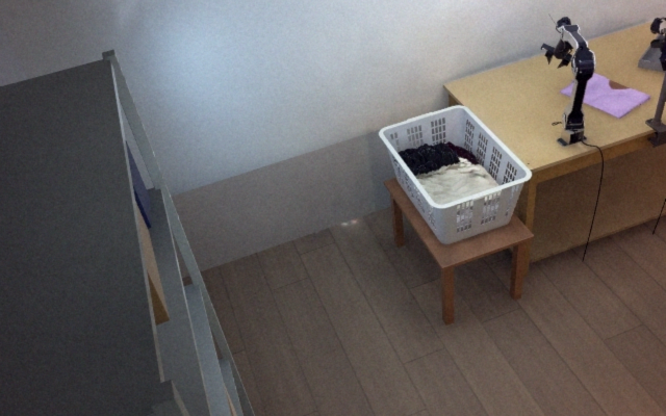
Tell me the distance from the viewpoint to point column 213, row 165. Measure in feet. -> 9.9
Estimate the real-world distance between the white laundry basket seen at column 454, row 134 and point column 220, row 243. Measure in feet. -> 4.2
Is it point column 594, row 333 or point column 220, row 243 that's closer to the camera? -> point column 594, row 333
what depth is the white laundry basket seen at column 454, row 134 at
Measure in feet. -> 10.1
What depth does the camera see point column 565, row 242 at in feet? -> 10.1
Camera-to-point column 657, row 97 range in feet? -> 9.4
What is the depth value of point column 302, row 15 in feet? -> 9.0
